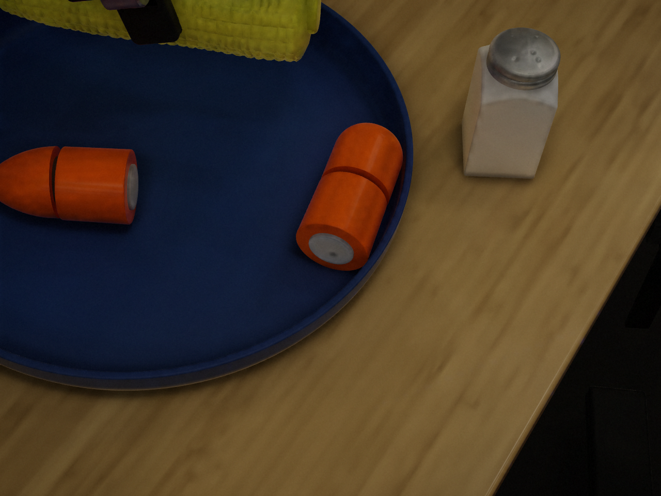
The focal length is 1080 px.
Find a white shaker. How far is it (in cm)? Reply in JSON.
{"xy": [523, 89], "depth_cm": 46.4}
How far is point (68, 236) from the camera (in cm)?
48.3
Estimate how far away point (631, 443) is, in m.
1.24
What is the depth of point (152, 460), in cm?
42.7
